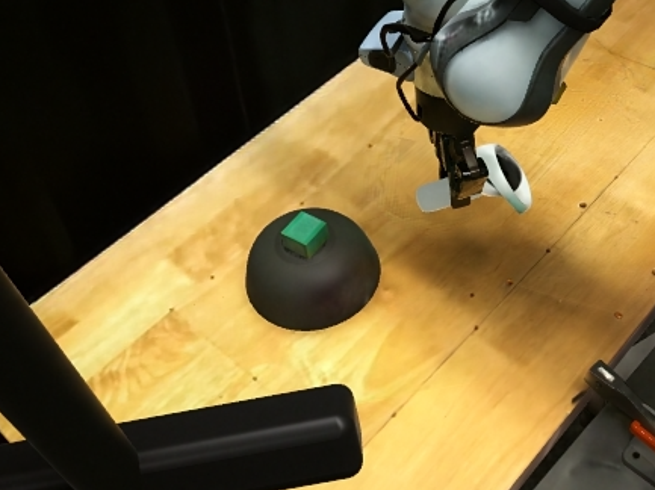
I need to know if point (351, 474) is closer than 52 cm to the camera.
yes

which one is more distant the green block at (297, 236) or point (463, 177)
the green block at (297, 236)

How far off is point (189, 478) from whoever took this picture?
about 31.2 cm

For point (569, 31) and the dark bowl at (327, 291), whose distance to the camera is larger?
the dark bowl at (327, 291)

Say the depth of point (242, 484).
about 31.4 cm

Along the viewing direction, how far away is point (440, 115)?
about 75.3 cm

